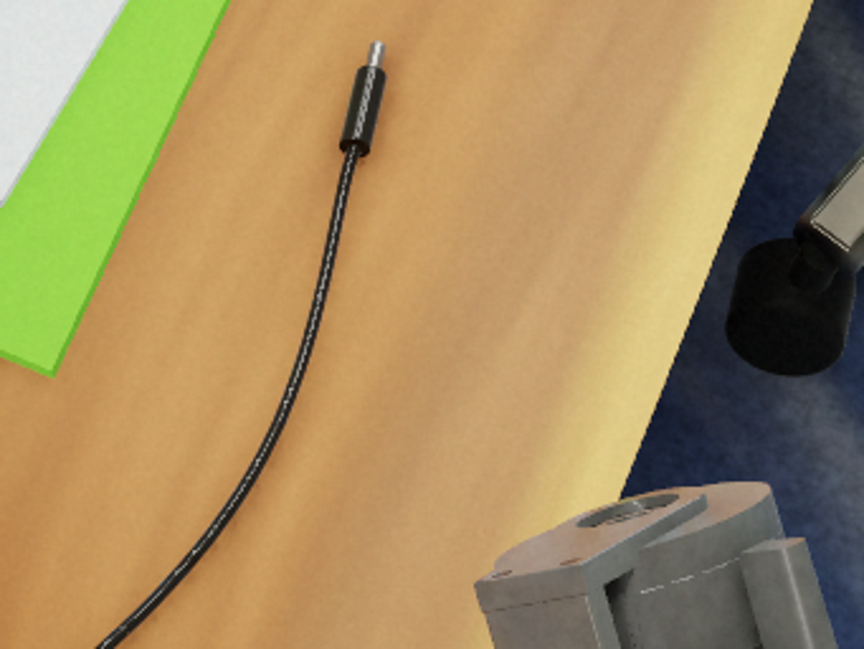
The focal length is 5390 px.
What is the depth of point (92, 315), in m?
1.552
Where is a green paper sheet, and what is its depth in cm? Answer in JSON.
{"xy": [186, 3], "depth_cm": 162.2}
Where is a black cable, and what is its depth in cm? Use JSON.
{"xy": [368, 100], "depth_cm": 161.4}
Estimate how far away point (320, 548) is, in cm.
153.2
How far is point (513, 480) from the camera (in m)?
1.565
